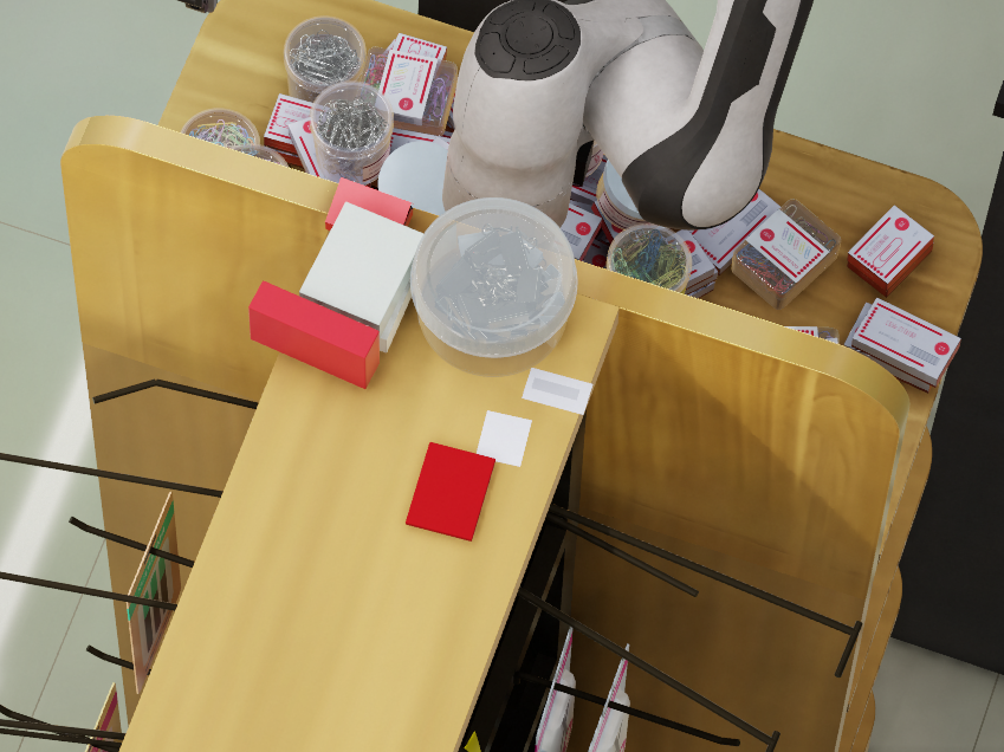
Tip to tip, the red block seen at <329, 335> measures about 0.1 meters.
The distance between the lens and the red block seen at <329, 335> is 3.6 meters.
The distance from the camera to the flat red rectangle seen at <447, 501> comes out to 3.6 meters.
